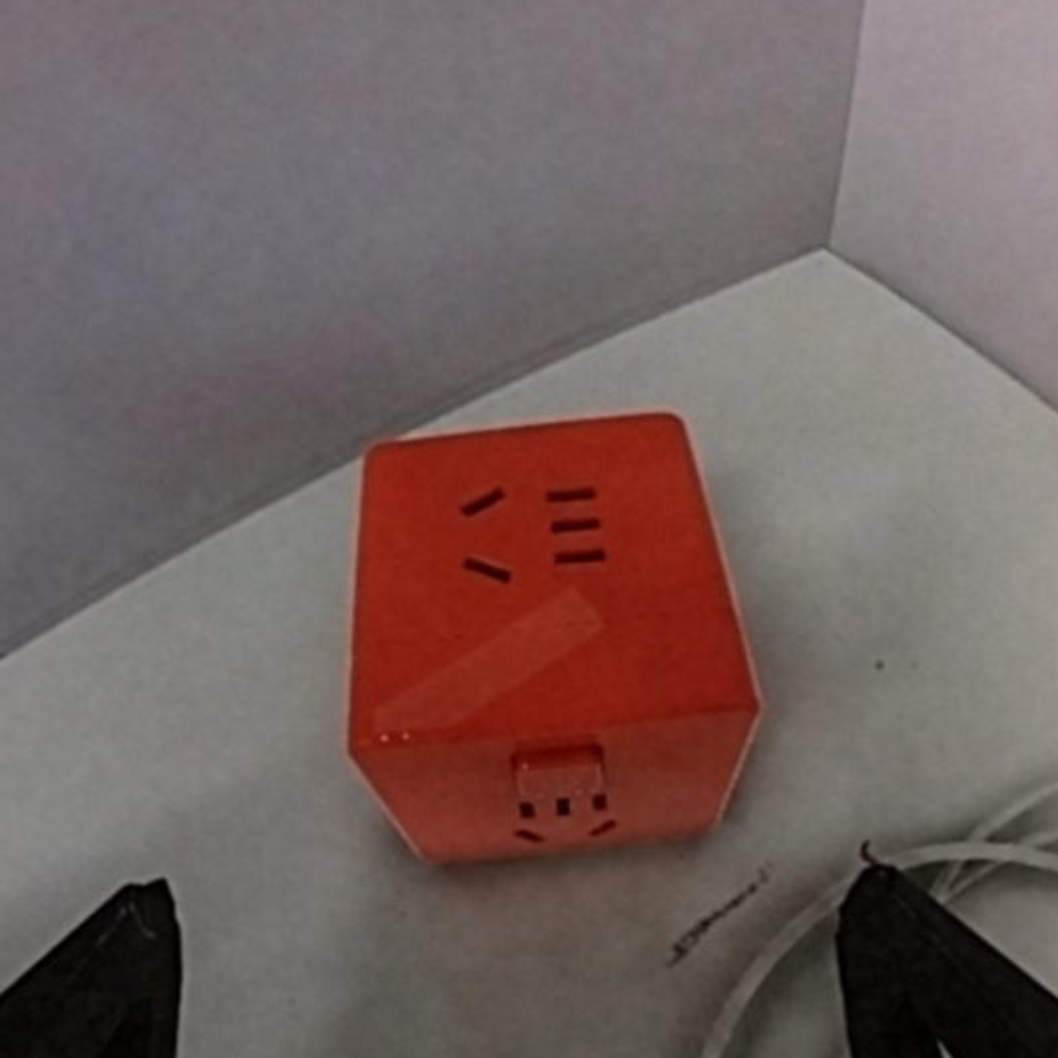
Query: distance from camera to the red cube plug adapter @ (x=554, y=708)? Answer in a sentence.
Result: The depth of the red cube plug adapter @ (x=554, y=708) is 10.9cm.
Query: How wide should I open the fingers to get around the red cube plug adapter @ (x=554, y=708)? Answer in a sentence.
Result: For the red cube plug adapter @ (x=554, y=708), the width is 5.7cm.
